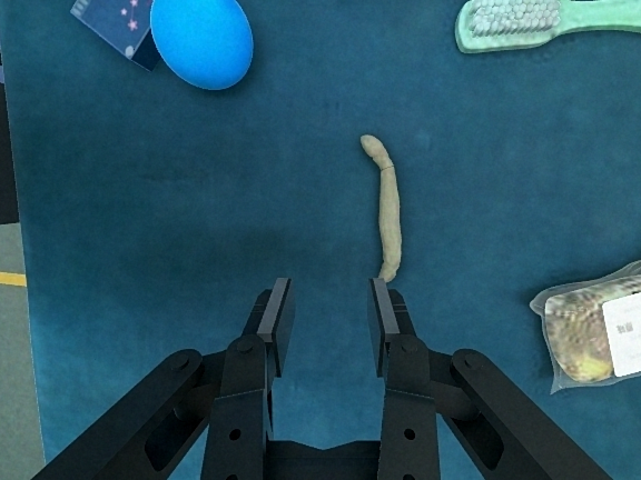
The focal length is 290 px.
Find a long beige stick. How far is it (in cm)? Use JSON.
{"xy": [388, 189], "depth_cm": 23.4}
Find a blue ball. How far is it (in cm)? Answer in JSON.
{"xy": [193, 36], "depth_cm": 17.1}
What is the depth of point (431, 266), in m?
0.258
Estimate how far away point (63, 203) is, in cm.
25.1
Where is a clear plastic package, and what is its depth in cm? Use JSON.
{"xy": [620, 336], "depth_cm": 23.0}
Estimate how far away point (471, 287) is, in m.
0.262
